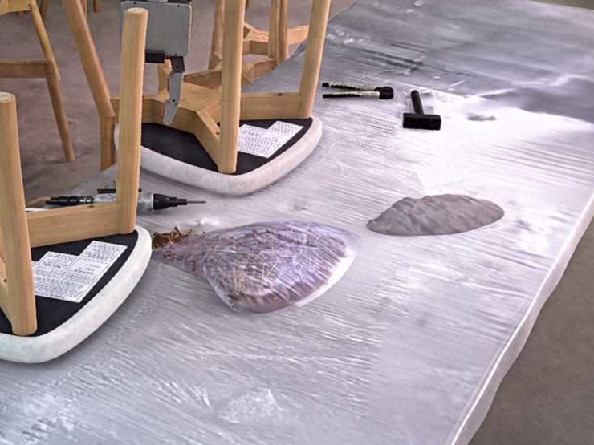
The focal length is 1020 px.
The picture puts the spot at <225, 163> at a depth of 2.17 meters.
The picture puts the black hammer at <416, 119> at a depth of 2.57 meters.
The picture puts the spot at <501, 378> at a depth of 1.80 meters.
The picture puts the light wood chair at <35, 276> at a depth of 1.77 meters.
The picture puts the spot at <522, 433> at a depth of 2.71 meters.
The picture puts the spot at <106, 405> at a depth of 1.57 meters.
